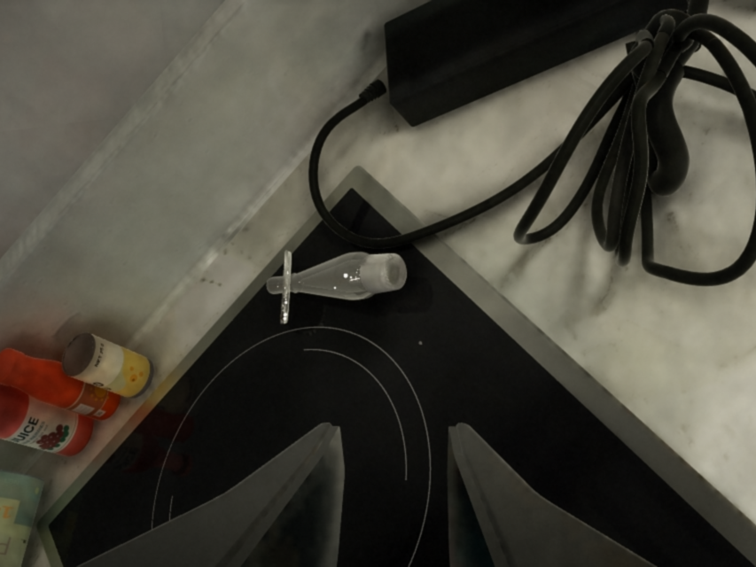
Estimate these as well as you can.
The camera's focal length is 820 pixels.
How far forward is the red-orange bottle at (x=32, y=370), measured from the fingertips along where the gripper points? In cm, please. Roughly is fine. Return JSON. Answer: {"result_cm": 24}
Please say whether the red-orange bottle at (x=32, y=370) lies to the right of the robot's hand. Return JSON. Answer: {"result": false}
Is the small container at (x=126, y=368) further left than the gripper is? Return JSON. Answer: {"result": true}
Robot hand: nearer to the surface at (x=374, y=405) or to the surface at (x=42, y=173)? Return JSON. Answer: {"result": "surface at (x=374, y=405)"}
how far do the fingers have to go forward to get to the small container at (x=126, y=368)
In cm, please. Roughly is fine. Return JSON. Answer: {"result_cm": 26}
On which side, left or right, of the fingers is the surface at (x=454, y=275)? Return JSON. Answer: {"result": "right"}
